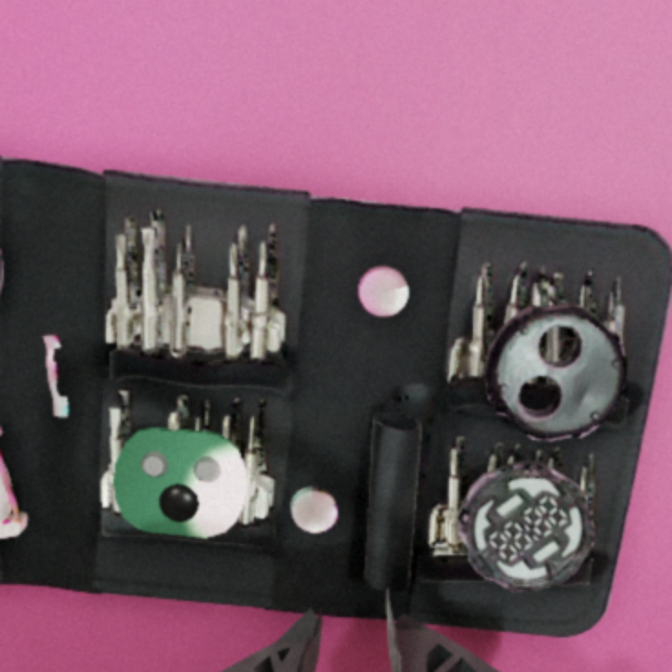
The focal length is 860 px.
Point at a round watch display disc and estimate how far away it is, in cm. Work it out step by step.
Pixel: (499, 534)
Opposite edges: (464, 545), (587, 507)
Size in the image = √((587 - 464)² + (545 - 507)²) = 129 px
Actual size ≈ 3.1 cm
Distance from the camera = focal length · actual size / size in the image = 860 · 3.1 / 129 = 20.7 cm
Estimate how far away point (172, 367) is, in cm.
19.9
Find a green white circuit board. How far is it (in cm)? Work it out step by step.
Pixel: (165, 473)
Opposite edges: (113, 475), (247, 489)
Size in the image = √((247 - 113)² + (489 - 475)²) = 135 px
Actual size ≈ 3.2 cm
Distance from the camera = focal length · actual size / size in the image = 860 · 3.2 / 135 = 20.4 cm
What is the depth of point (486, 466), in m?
0.215
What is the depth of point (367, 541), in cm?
21.5
